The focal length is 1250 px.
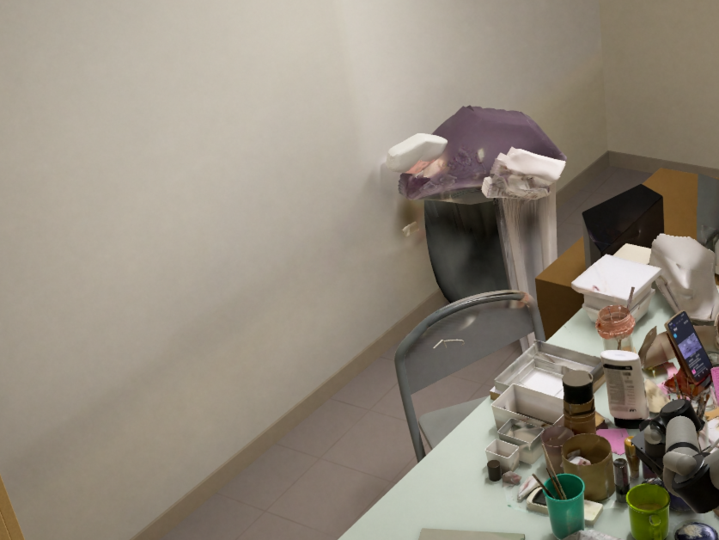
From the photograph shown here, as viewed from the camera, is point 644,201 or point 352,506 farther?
point 352,506

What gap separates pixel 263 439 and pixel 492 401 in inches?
57.13

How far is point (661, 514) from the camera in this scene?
252.0cm

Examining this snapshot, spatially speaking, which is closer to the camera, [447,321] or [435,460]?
[435,460]

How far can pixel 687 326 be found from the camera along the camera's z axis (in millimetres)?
2945

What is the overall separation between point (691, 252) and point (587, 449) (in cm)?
79.5

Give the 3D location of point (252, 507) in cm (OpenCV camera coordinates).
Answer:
(-34.9, 77.8, 410.5)

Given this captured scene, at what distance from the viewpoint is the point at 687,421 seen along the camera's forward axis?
231.0cm

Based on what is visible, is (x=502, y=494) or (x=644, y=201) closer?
(x=502, y=494)

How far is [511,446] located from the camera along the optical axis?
111.48 inches

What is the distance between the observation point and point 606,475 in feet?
8.768

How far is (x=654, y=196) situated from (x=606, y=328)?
2.615 feet

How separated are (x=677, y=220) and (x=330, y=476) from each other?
1.413 m

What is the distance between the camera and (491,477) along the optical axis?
2802 millimetres

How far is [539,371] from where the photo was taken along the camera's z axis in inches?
122.11

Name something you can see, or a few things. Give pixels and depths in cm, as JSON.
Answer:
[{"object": "phone", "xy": [690, 355], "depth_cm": 293.4}, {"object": "large white bottle", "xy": [616, 362], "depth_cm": 280.9}, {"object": "white box lid", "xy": [607, 281], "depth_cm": 322.1}, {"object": "tall brown black cylinder", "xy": [581, 396], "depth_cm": 274.5}]

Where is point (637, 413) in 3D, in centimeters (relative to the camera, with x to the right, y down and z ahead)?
(63.8, 32.8, 285.8)

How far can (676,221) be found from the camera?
3.993 metres
